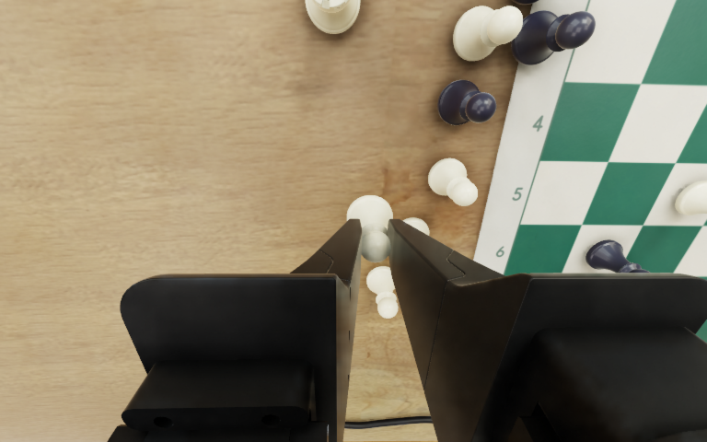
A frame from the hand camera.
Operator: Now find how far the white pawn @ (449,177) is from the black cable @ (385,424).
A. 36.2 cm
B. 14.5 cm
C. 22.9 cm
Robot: C
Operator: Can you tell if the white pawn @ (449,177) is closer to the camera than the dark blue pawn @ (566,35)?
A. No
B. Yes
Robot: A
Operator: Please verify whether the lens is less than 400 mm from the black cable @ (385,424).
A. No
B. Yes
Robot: B
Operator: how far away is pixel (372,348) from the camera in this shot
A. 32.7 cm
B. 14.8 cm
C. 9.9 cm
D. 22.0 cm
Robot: D
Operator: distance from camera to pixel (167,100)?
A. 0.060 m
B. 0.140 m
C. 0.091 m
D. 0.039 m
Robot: B
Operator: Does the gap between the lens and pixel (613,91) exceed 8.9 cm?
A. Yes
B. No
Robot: A
